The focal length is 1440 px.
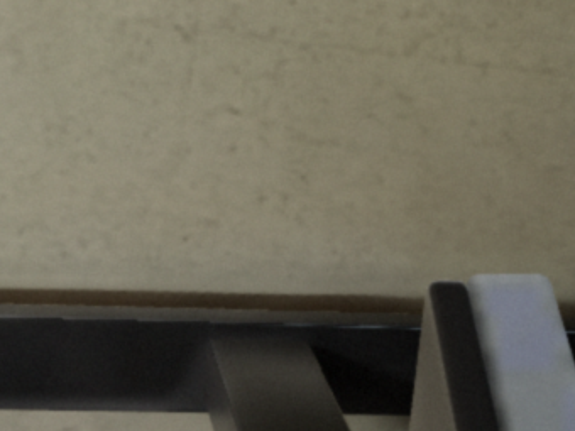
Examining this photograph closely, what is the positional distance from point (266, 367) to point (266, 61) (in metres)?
0.253

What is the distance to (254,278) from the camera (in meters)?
1.227

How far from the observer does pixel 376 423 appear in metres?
1.294

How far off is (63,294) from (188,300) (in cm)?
10.6

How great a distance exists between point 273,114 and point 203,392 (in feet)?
0.768

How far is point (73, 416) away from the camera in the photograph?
1237 mm

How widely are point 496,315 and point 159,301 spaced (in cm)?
114.3

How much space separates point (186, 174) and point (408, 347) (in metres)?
0.227

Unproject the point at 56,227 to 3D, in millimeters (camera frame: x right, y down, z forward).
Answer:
(-190, 10, 1179)

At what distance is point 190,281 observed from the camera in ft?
3.993

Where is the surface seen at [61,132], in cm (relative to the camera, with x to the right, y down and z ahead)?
(-18.2, -6.7, 115.4)

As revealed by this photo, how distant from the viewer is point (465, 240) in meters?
1.253

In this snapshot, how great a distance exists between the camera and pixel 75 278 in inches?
47.11

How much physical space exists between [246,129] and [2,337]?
26.3cm

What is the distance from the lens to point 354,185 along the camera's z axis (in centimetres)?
121.7

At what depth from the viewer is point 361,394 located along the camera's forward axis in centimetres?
116.0

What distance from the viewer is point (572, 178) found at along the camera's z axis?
1252 millimetres

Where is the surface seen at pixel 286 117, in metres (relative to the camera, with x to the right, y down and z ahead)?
(-0.001, -0.081, 1.186)
